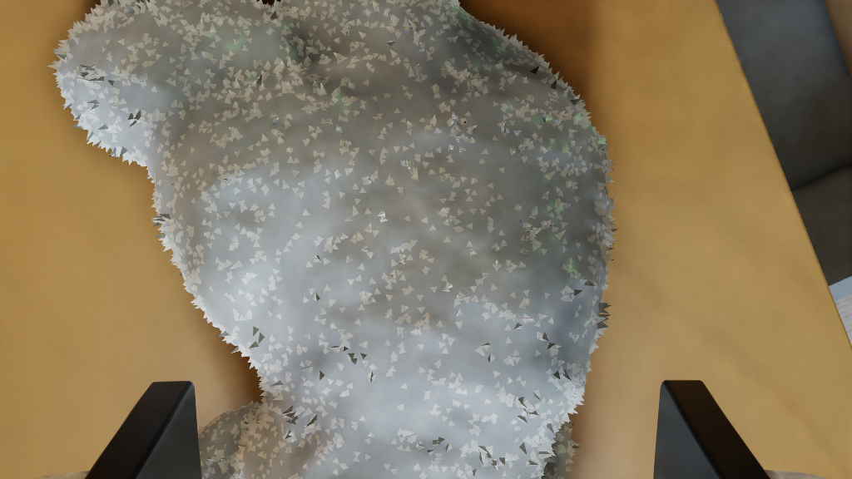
how far do I still have to push forward to be even with the point at (x=61, y=432)
=> 5.9 cm
Along the approach axis, how far is the point at (x=466, y=149) ahead of the jaws?
=> 1.0 cm
So is the point at (x=61, y=432) left of the fingers, or right of them?
=> left
Along the gripper's forward direction, how far do the fingertips have left to the point at (x=17, y=453)?
=> 5.9 cm
